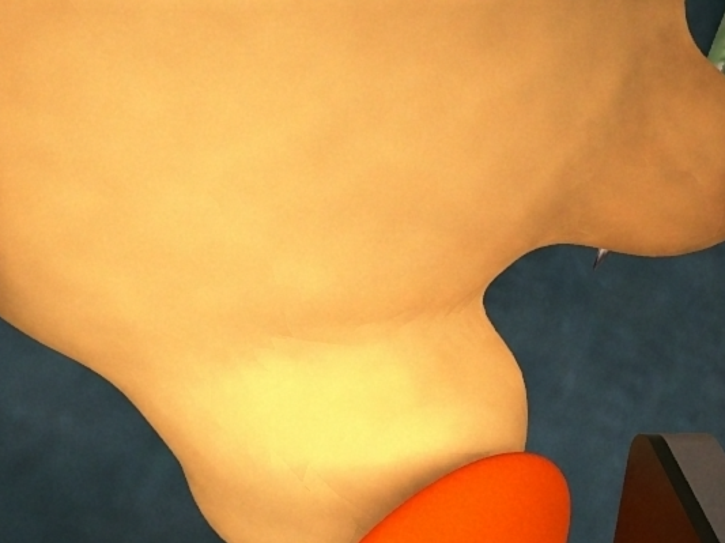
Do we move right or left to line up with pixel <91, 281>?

left

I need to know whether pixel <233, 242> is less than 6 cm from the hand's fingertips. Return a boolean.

true

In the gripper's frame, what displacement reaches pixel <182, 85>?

0.9 cm left; 4.3 cm up; 0.5 cm forward

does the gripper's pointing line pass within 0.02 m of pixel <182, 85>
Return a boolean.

false

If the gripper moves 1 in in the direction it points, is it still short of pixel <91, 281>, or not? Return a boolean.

false

